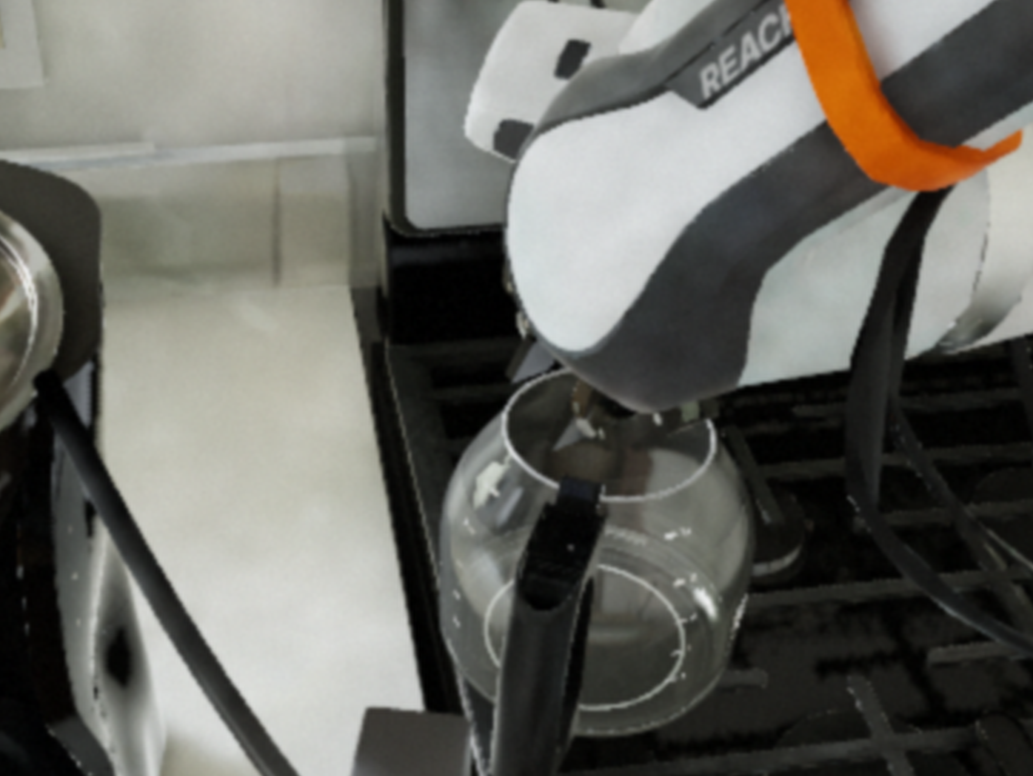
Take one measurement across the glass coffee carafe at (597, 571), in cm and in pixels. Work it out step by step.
True size ≈ 17.6 cm
Edge pixels: (533, 382), (651, 730)
Apparent size = √((651 − 533)² + (730 − 382)²) = 367 px
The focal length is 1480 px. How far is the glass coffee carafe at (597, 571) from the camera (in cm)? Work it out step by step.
Depth = focal length × true size / apparent size = 1480 × 17.6 / 367 = 71.0 cm
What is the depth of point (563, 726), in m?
0.674
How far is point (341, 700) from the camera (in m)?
0.778
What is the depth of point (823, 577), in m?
0.882
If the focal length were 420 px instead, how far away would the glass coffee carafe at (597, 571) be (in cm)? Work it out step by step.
Depth = focal length × true size / apparent size = 420 × 17.6 / 367 = 20.1 cm
